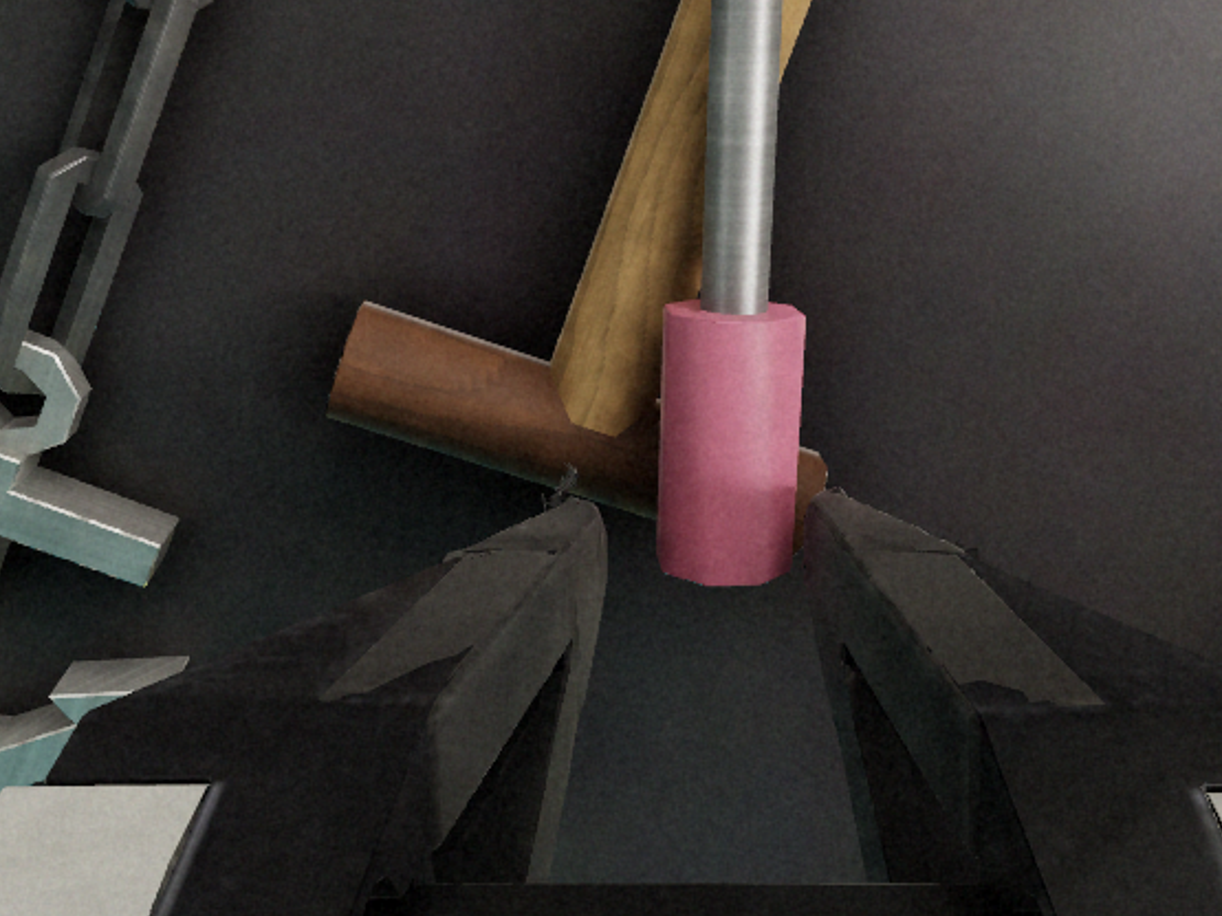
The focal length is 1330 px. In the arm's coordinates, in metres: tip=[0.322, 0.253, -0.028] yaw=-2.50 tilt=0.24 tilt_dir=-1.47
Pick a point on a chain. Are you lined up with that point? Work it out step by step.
Chain: at (157, 27)
Going straight down, the gripper lands at: (696, 488)
Offset right in the picture ≈ -0.061 m
Offset up in the picture ≈ 0.058 m
Picture right, in the arm's axes = (cos(yaw), sin(yaw)) = (cos(-2.50), sin(-2.50)) = (-0.801, -0.598)
Picture up, in the arm's axes = (-sin(yaw), cos(yaw)) = (0.598, -0.801)
Move = offset right × picture right + offset up × picture up = -0.061 × (-0.801, -0.598) + 0.058 × (0.598, -0.801) = (0.084, -0.010) m
New position = tip + move = (0.322, 0.253) + (0.084, -0.010) = (0.406, 0.243) m
Length of the move = √(0.084² + (-0.010)²) = 0.085 m
Lined up (within 0.02 m)? 0.085 ≥ 0.02, so no
